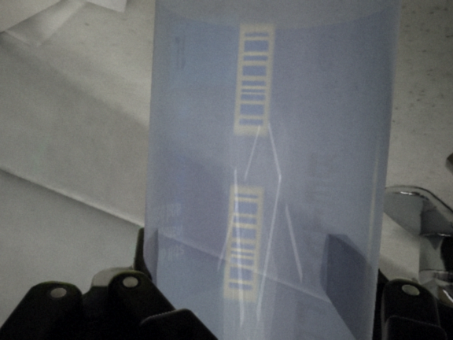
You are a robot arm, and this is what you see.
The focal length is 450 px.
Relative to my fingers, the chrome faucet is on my right.
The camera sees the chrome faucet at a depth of 511 millimetres.
